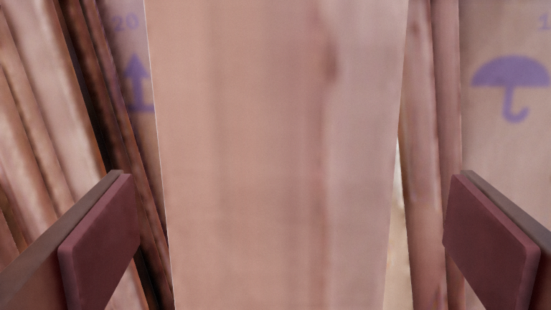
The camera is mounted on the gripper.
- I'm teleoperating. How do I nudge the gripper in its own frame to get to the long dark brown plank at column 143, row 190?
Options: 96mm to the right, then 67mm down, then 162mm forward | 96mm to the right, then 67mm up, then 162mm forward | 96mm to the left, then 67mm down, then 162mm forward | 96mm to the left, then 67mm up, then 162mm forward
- 96mm to the left, then 67mm down, then 162mm forward
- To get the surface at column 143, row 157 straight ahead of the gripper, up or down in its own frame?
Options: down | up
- down
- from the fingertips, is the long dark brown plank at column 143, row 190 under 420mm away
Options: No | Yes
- Yes
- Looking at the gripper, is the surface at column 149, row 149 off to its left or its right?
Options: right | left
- left
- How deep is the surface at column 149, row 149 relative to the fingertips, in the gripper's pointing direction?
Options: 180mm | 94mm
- 180mm
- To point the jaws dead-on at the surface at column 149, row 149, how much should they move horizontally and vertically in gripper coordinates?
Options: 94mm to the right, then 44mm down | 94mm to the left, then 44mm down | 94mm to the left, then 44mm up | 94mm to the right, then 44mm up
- 94mm to the left, then 44mm down
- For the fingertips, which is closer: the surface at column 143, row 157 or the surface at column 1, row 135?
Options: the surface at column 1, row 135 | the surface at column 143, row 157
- the surface at column 1, row 135
